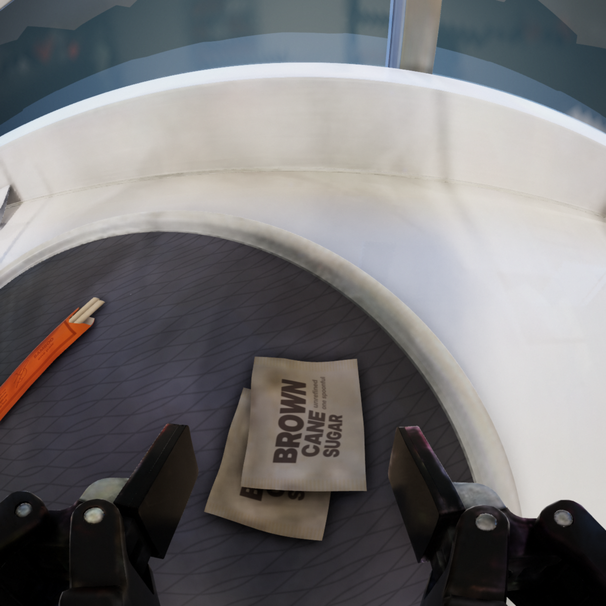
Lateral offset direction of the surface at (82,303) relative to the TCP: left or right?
left
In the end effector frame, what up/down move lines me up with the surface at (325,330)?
up: 1.6 centimeters
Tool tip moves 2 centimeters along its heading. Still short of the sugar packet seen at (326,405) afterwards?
yes
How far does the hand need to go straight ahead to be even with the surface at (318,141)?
22.6 centimeters
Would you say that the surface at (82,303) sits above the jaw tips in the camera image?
yes
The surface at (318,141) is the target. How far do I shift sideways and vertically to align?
right: 1.9 centimeters / up: 16.2 centimeters
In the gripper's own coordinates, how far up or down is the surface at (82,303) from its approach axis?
up: 2.7 centimeters
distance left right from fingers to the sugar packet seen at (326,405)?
right: 1.4 centimeters
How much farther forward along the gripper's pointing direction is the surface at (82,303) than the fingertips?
8.9 centimeters
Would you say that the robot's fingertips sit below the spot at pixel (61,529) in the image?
no
